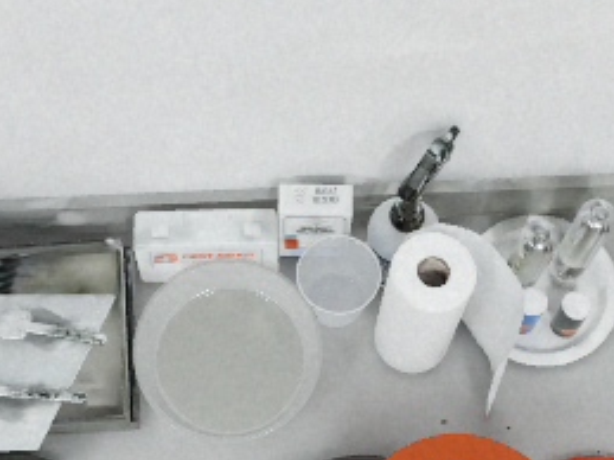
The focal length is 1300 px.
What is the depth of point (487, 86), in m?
1.588
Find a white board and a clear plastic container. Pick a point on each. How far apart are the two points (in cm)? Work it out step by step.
White board: pixel (27, 378), depth ≈ 175.3 cm
Clear plastic container: pixel (195, 347), depth ≈ 186.0 cm
Gap in the image plane ≈ 22.5 cm
Depth gap = 186.0 - 175.3 = 10.7 cm
Straight-line distance = √(gap in the image plane² + depth gap²) = √(22.5² + 10.7²) = 24.9 cm
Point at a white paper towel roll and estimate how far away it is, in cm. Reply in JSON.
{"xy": [418, 283], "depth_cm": 160.9}
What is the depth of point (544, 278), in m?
1.901
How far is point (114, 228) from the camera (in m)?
1.930
